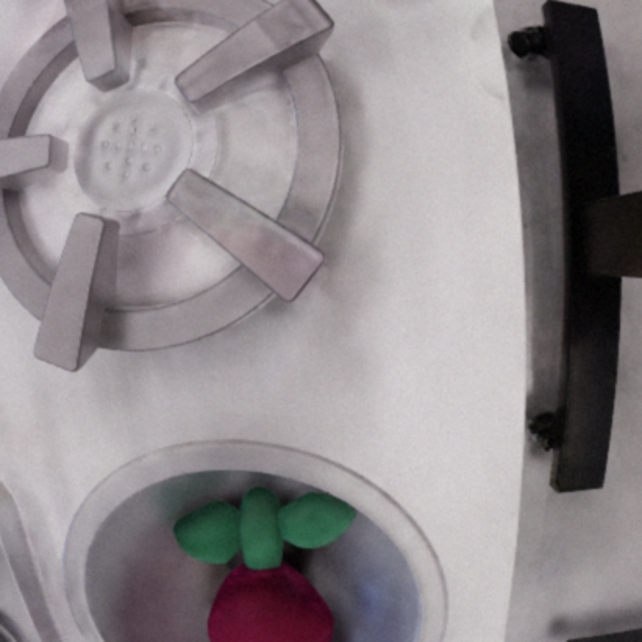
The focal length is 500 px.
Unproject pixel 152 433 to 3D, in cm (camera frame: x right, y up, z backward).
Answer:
(-6.0, -3.9, -16.7)

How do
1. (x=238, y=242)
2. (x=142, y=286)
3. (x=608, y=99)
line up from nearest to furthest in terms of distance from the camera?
(x=238, y=242) < (x=142, y=286) < (x=608, y=99)

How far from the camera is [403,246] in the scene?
159mm

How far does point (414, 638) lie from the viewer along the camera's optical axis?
178mm

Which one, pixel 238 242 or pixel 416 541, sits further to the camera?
pixel 416 541

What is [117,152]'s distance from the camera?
143 millimetres

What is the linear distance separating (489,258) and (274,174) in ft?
0.24

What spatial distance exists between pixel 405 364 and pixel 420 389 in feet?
0.03

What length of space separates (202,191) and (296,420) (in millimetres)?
80

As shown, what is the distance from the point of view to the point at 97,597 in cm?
18.4

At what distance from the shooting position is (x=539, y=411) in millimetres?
603

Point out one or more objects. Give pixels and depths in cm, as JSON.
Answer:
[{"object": "magenta toy", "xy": [296, 620], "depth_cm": 18.5}]

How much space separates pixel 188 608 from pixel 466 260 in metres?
0.22

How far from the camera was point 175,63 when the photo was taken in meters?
0.14

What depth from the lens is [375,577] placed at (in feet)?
0.70

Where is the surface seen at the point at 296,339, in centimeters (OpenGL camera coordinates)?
(-0.8, -0.6, -16.3)

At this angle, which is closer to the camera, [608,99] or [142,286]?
[142,286]

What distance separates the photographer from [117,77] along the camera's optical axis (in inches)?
5.33
